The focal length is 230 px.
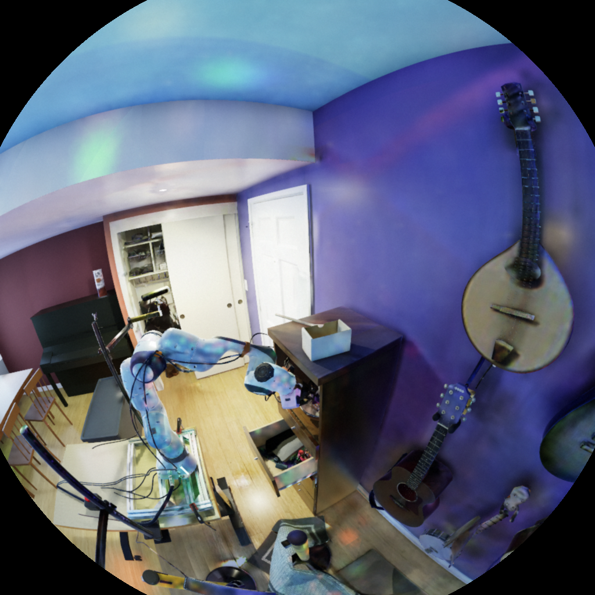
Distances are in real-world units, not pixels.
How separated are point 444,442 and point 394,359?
1.481 feet

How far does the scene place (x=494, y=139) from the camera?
0.35 m

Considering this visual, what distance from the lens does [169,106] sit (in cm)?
63.3

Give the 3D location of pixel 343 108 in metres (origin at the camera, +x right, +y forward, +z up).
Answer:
(0.207, 0.780, 0.858)

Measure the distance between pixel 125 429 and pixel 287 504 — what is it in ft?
4.98

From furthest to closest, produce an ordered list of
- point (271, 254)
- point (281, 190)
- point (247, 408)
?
point (247, 408) > point (271, 254) > point (281, 190)

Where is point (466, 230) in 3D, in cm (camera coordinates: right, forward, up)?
(49.7, 53.0, 19.8)

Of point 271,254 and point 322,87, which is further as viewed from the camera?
point 271,254

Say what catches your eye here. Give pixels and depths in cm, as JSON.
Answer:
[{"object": "acoustic guitar", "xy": [426, 476], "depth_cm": 62.4}, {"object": "mandolin", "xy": [524, 288], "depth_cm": 34.5}, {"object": "small open box", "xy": [316, 346], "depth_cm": 69.1}]

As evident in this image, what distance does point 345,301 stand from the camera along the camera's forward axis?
1.13 m

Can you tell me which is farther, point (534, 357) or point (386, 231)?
point (386, 231)

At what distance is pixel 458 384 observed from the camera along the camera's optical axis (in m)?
0.51

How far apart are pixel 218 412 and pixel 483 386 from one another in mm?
2438

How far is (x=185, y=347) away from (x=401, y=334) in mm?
763

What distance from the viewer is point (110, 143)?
563mm

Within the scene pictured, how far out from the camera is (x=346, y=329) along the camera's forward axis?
742 millimetres

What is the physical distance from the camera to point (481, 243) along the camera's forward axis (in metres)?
0.49

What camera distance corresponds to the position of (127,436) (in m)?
1.38
